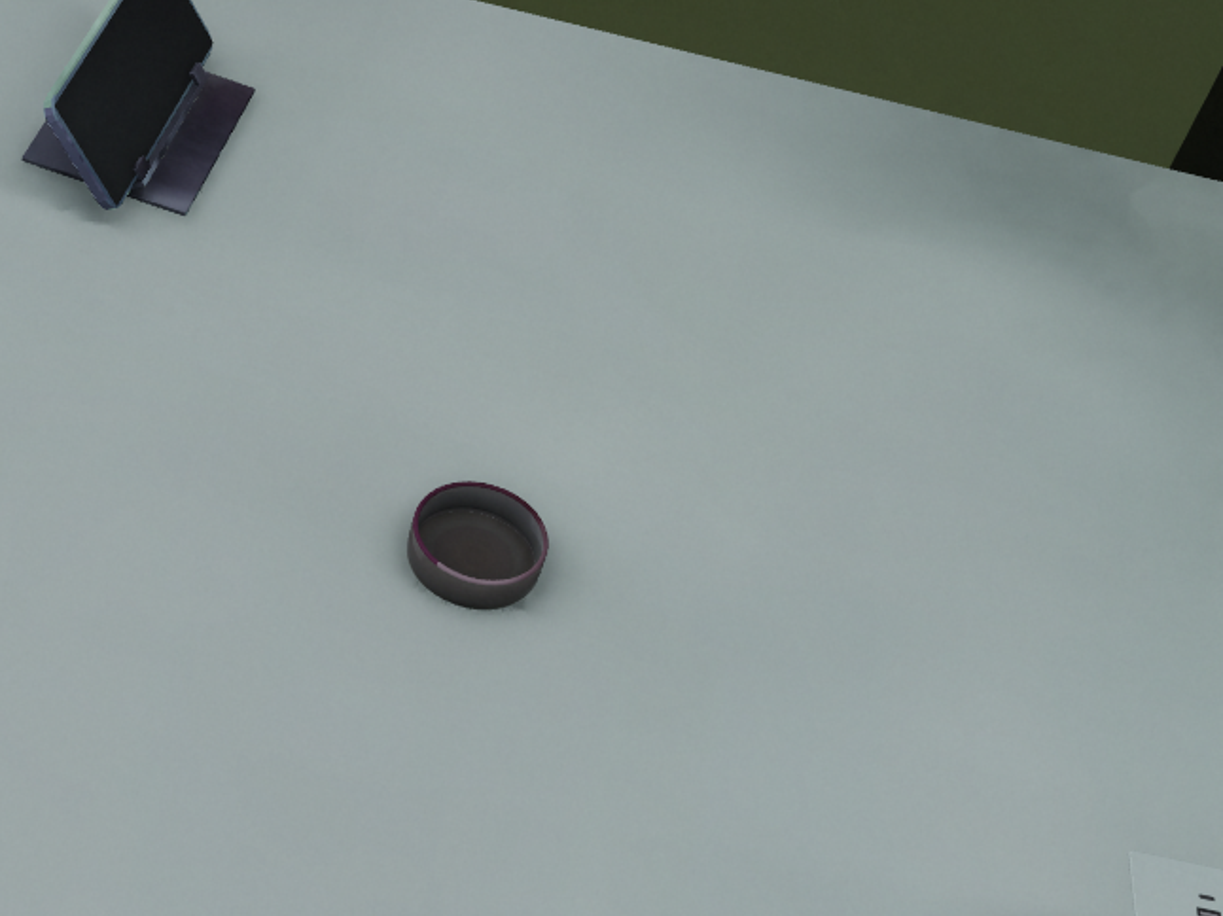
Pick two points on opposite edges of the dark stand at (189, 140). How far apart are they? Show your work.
Real size ~ 3.3 cm
Edges: (166, 128), (217, 156)
Apparent size = sqrt((217 - 166)**2 + (156 - 128)**2) = 58 px
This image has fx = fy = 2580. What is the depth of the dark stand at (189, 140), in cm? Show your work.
Distance = focal length * real size / apparent size = 2580 * 3.3 / 58 = 146.8 cm
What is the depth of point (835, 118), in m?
1.602
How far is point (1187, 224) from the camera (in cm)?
160.8
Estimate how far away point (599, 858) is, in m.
1.170
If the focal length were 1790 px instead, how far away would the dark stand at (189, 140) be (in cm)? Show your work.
Distance = focal length * real size / apparent size = 1790 * 3.3 / 58 = 101.8 cm
